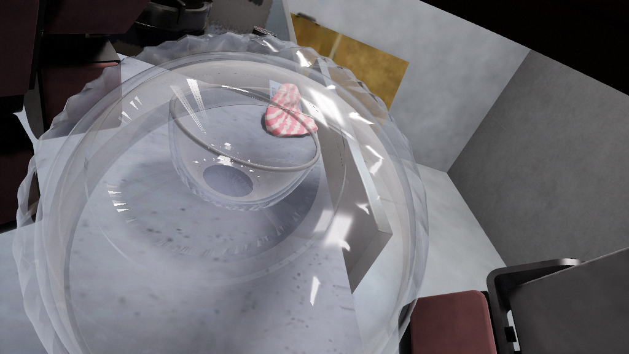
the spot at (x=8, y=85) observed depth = 102mm
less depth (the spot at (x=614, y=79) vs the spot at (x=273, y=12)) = The spot at (x=614, y=79)
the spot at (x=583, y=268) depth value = 104mm
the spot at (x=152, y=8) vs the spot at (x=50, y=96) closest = The spot at (x=50, y=96)
